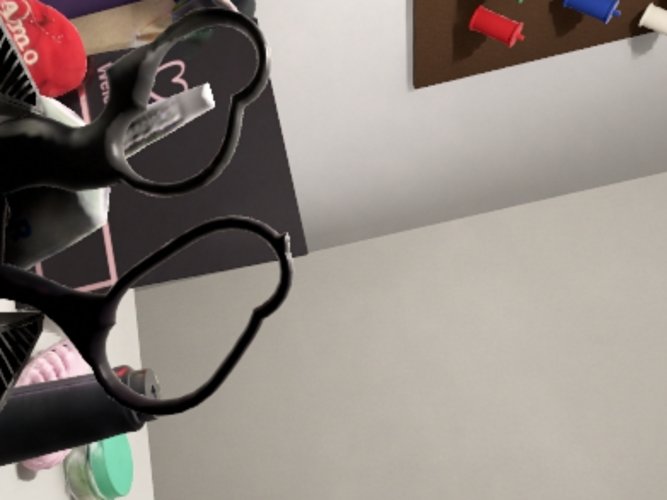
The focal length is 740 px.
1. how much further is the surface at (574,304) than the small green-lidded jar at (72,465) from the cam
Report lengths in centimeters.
Relative to the small green-lidded jar at (72,465), the surface at (574,304) is further back by 85 cm.
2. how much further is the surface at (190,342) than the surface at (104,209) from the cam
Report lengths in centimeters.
Relative to the surface at (104,209), the surface at (190,342) is further back by 130 cm.
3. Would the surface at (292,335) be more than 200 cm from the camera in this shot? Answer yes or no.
No
